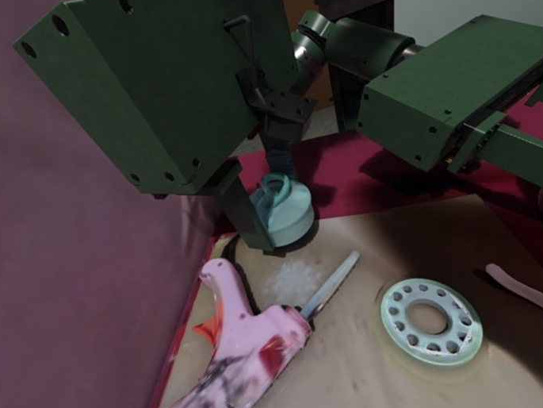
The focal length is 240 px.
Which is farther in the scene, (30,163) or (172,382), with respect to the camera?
(172,382)

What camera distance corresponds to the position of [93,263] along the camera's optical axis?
15.3 centimetres

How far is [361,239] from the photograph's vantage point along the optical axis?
211 mm

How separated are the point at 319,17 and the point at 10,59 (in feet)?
0.86

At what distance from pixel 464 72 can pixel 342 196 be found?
0.463ft

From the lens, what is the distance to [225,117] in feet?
0.41

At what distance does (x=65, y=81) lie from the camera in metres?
0.09

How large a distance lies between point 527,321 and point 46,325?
265 millimetres

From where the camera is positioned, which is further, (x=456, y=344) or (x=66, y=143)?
(x=66, y=143)

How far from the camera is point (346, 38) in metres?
0.24

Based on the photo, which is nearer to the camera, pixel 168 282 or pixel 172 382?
pixel 172 382

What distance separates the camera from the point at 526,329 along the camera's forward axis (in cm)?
13.0

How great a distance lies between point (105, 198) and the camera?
0.555ft

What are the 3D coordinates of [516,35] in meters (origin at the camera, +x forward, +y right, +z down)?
(0.193, 0.198, -0.135)

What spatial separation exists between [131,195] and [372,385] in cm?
21.1

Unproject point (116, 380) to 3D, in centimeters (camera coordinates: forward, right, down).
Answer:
(15.1, -10.0, 11.3)

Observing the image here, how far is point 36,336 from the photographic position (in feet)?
0.40
